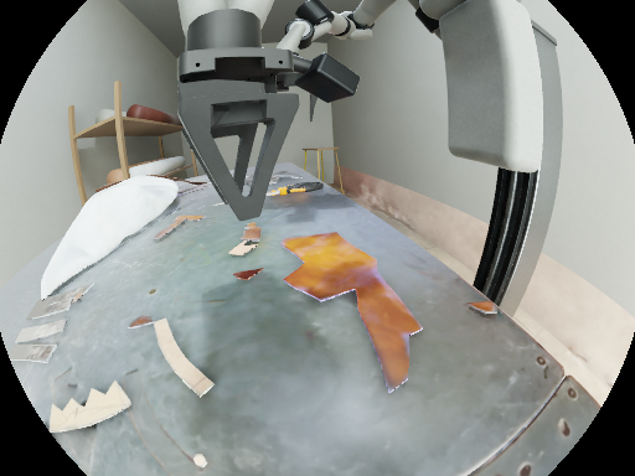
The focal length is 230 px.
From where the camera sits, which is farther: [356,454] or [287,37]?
[287,37]

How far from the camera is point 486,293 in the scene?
1.318 feet

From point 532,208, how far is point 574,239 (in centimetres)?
111.1

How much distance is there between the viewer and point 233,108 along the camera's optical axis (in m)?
0.103

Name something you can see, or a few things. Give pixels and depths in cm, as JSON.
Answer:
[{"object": "large white folded hide", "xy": [134, 197], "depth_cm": 35.8}, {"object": "tan zigzag scrap", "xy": [114, 393], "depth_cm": 7.9}, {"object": "curved tan strip", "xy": [192, 381], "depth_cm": 10.4}]

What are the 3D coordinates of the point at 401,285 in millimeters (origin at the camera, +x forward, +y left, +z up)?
(185, -72, -41)

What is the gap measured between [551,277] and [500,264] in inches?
45.00

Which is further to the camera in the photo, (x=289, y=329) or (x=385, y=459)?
(x=289, y=329)

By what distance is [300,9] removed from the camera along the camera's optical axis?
0.942ft

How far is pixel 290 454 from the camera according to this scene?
71 millimetres

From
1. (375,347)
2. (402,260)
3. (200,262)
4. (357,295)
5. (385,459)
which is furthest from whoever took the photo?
(200,262)

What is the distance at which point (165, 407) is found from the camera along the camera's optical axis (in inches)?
3.36

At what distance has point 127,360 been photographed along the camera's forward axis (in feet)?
0.360

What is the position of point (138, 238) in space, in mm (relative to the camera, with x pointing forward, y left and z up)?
(329, 330, -1)

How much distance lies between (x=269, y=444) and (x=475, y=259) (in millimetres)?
1901

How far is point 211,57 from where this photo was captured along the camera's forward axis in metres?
0.080

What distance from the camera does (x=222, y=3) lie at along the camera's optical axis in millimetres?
85

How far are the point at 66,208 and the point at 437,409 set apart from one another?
2.041 m
